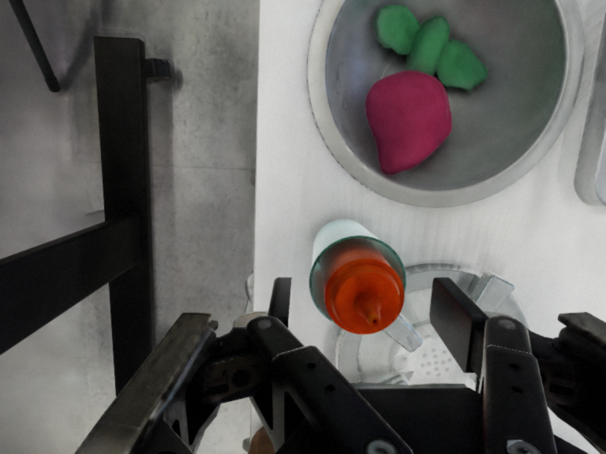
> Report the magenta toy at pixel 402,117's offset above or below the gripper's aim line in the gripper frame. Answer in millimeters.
The TCP, moving up or down in the gripper's frame to center on the magenta toy at pixel 402,117, needs to go 77 millimeters up.
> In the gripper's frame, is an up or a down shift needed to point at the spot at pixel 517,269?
In the gripper's own frame, pointing straight at the spot at pixel 517,269 requires the gripper to move down.
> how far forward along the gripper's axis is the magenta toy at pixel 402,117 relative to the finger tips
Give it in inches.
Around 3.7 inches forward.
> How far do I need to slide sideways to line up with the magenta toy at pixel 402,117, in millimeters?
38 millimeters right to line up with the magenta toy at pixel 402,117.
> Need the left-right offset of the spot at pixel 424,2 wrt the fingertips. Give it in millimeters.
About 58 millimeters right, I think.
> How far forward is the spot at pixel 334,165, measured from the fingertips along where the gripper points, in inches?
3.3 inches from the fingertips.
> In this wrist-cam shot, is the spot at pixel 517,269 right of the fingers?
yes
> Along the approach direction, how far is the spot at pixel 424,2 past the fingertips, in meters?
Around 0.134 meters to go.
